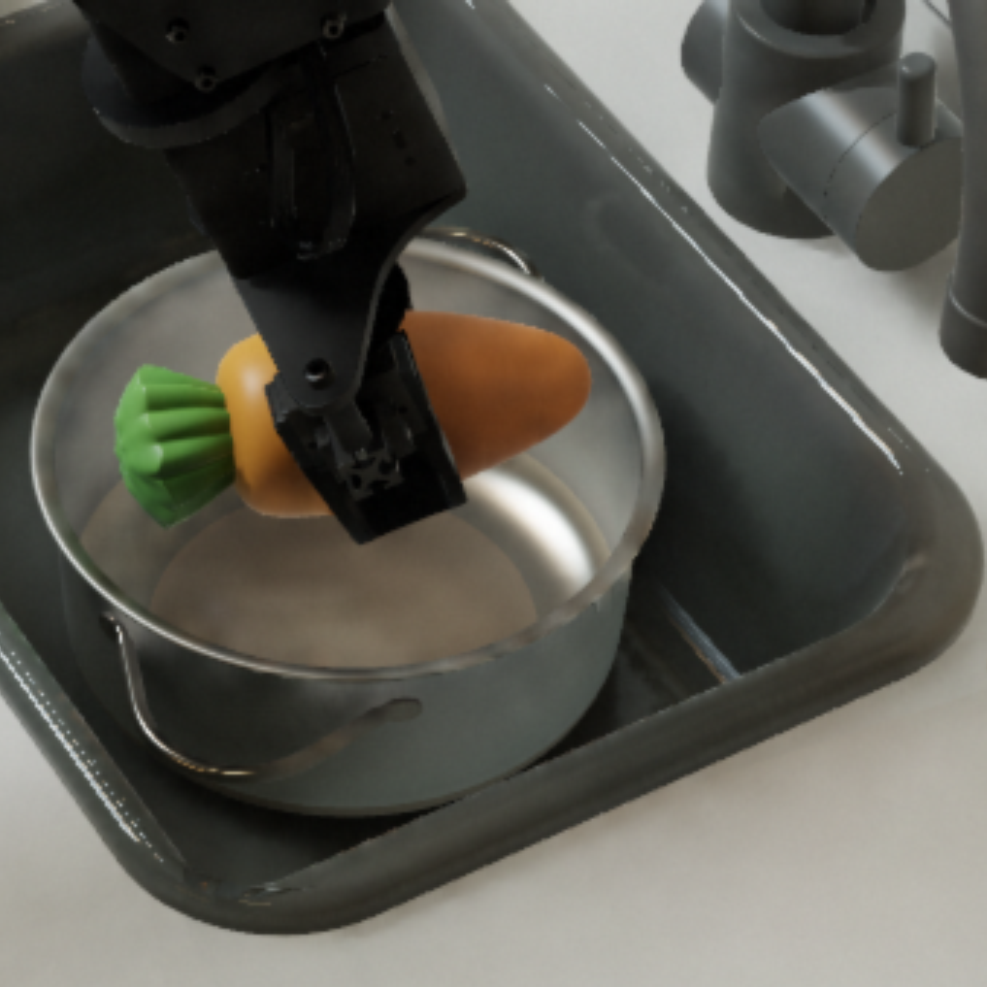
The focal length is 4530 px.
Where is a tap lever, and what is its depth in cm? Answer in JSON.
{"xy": [924, 176], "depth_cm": 86.8}
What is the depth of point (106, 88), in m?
0.79
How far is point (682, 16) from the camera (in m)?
0.95
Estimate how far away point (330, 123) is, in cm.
77.1
